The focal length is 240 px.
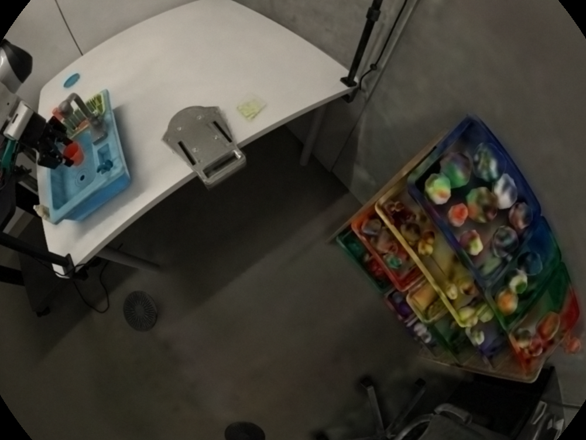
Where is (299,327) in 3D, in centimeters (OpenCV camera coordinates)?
(3.1, 53.1, 108.2)

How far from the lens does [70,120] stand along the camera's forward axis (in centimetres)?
47.9

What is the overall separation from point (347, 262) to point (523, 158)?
3.132ft

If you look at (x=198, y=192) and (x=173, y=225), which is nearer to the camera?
(x=173, y=225)

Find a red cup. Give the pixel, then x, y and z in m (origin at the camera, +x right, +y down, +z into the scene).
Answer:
(78, 154), at (-0.526, -0.158, 0.395)

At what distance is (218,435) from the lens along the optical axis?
834mm

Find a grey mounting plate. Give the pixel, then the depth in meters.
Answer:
(201, 141), 0.572 meters

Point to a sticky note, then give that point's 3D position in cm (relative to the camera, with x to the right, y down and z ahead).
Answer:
(248,102), at (-13.6, -35.8, 65.4)

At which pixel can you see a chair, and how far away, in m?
(440, 424), 0.532 m

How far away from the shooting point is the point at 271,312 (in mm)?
1091

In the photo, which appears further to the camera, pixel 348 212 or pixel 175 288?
pixel 348 212

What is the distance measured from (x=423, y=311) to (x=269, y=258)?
77.1cm

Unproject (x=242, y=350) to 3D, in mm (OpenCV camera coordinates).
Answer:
(-246, 636, 1013)

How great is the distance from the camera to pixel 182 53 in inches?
28.42

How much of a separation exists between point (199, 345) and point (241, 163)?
3.055ft

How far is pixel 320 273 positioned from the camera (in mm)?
1179

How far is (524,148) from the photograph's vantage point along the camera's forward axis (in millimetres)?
418

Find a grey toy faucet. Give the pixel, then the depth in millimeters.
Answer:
[97, 134], 445 millimeters

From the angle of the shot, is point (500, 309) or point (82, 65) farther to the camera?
point (82, 65)

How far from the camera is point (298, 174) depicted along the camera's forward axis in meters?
1.34

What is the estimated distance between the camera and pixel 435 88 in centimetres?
56.4

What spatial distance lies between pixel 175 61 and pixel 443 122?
1.00 meters
